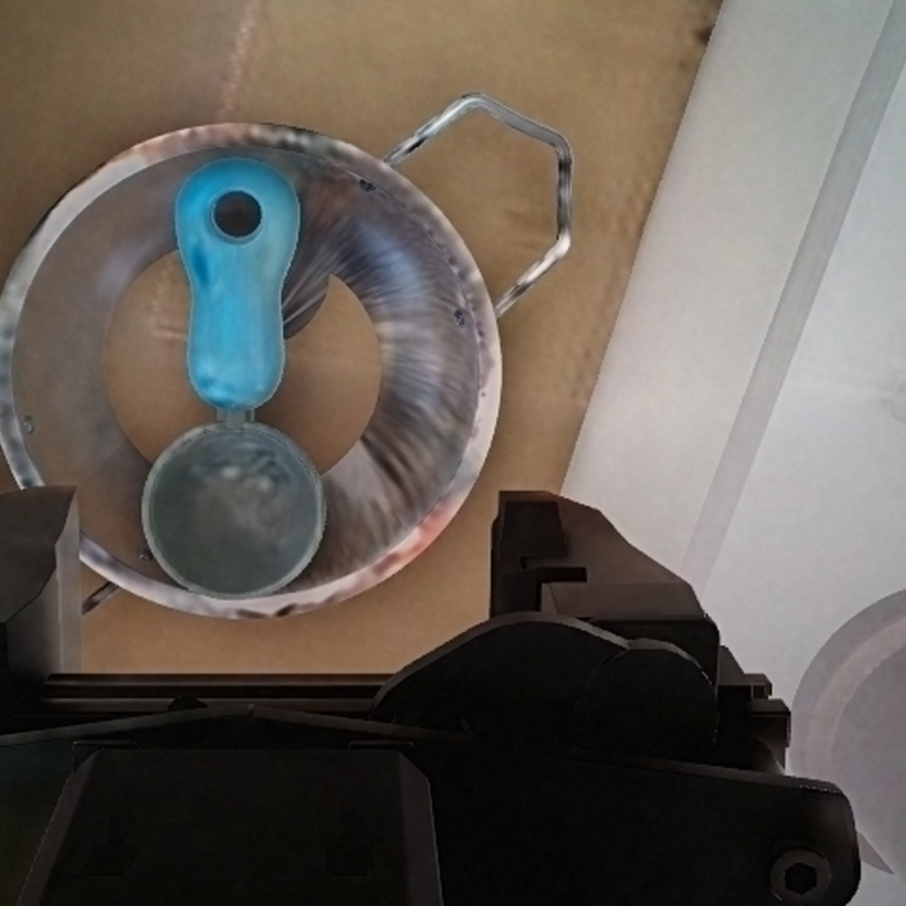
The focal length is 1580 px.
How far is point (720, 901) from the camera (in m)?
0.13
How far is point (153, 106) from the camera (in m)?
0.32
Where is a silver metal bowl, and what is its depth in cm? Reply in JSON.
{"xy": [408, 480], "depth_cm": 32.8}
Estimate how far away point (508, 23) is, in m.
0.32
